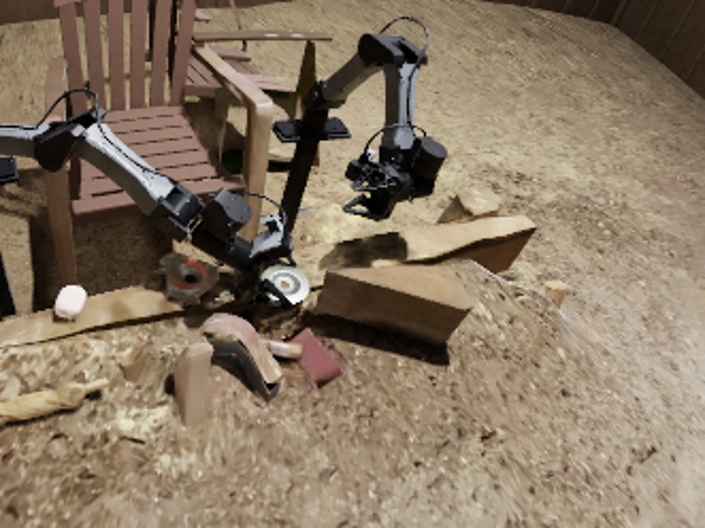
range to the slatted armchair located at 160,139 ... 54.0 inches
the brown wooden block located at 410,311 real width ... 5.2 inches
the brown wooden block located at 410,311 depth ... 38.9 inches
